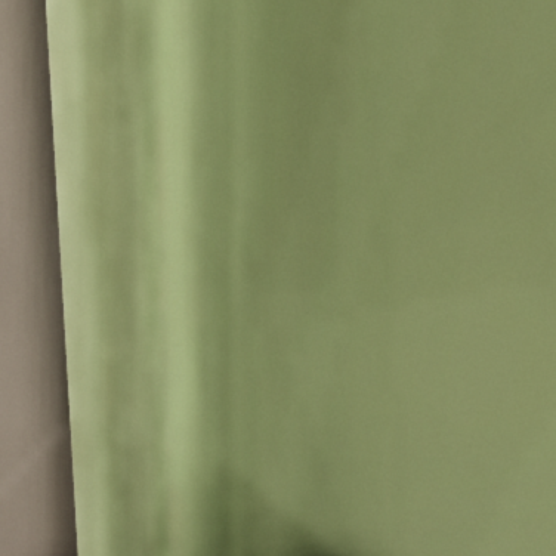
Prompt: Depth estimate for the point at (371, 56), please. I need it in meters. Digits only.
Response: 0.062

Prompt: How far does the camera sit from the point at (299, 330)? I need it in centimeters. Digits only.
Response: 6.7

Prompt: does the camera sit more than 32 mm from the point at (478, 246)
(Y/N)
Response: Y.

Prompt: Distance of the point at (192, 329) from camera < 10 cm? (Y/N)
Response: Y.

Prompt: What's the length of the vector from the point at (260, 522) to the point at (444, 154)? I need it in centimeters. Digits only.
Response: 2.6

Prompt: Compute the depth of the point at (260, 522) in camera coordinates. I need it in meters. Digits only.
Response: 0.070

